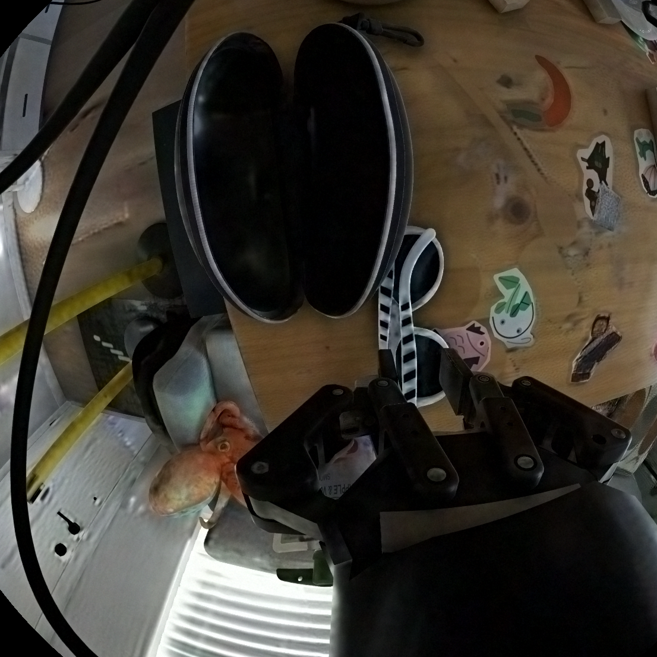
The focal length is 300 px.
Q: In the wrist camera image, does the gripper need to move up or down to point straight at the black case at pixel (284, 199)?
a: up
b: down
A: a
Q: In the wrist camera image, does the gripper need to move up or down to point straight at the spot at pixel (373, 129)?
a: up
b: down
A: a
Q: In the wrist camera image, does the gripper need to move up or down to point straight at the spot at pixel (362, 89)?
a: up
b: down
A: a
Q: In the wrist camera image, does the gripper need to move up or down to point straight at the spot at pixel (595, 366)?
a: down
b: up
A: a
